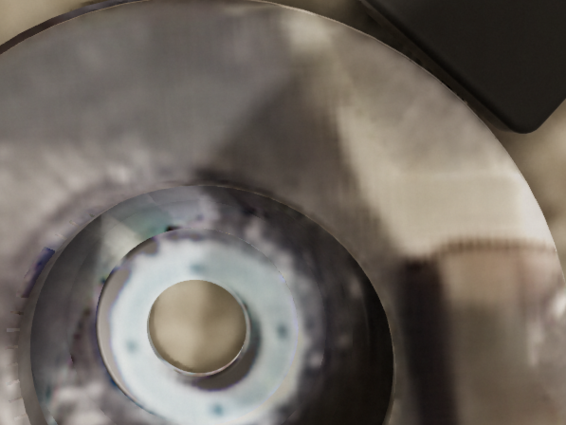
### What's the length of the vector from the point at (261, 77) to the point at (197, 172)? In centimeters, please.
1.6 cm.

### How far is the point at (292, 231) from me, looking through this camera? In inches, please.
4.6 in.

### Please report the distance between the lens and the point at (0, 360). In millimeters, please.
111 mm.

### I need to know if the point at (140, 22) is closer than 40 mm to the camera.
Nope.

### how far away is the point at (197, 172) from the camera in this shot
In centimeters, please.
10.5 cm.

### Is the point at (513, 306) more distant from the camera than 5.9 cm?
Yep.

